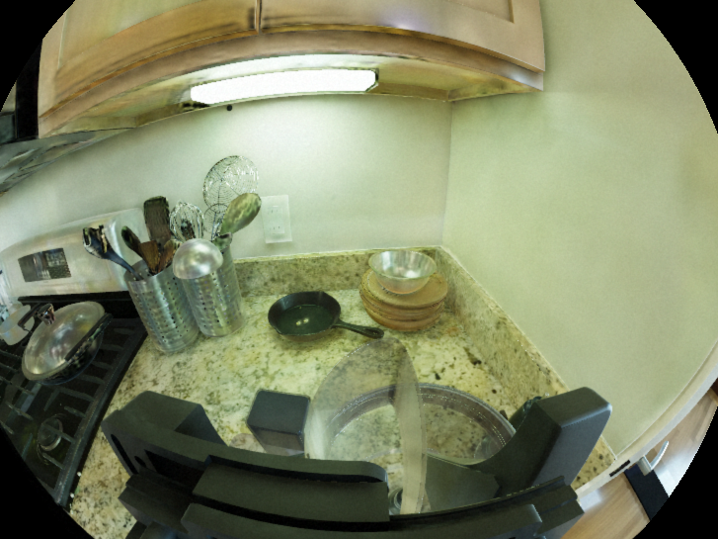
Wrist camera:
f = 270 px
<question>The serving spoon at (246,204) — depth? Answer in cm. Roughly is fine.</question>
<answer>44</answer>
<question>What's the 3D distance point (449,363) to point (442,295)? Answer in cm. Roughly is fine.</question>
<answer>14</answer>
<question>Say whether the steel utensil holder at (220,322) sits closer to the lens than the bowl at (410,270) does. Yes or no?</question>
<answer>yes</answer>
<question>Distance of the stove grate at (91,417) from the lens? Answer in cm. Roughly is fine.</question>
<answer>25</answer>
